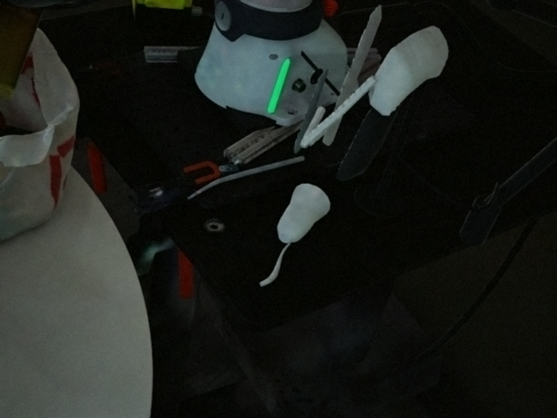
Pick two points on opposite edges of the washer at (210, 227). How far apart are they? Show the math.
Real size ≈ 2.5 cm
Opposite edges: (203, 227), (224, 227)
Size in the image = 224 − 203 = 21 px
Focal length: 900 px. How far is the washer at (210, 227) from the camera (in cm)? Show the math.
Depth = focal length × real size ÷ size in the image = 900 × 2.5 ÷ 21 = 107.1 cm
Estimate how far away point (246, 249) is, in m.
1.00
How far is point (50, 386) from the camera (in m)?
0.83
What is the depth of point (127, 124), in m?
1.13
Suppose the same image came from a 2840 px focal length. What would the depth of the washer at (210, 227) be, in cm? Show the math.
Depth = focal length × real size ÷ size in the image = 2840 × 2.5 ÷ 21 = 338.1 cm
